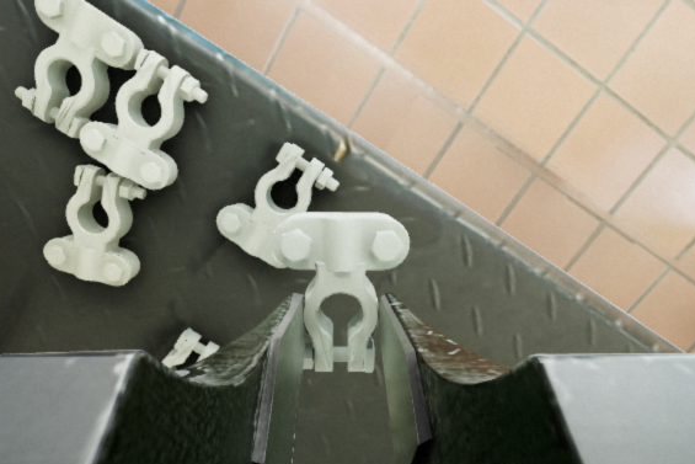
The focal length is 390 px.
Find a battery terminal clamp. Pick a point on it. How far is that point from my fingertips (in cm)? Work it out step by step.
Where the fingertips would meet: at (340, 290), depth ≈ 14.5 cm
Battery terminal clamp: at (86, 47), depth ≈ 18.6 cm
Forward = object depth − fingertip depth = 18.6 − 14.5 = 4.1 cm
Right of the fingertips ≈ -12.0 cm
Down from the fingertips ≈ -11.2 cm
Straight-line distance = √(forward² + right² + down²) = √(4.1² + (-12.0)² + (-11.2)²) = 16.9 cm
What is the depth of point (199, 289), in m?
0.24
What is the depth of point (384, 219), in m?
0.13
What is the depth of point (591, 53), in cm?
107.8
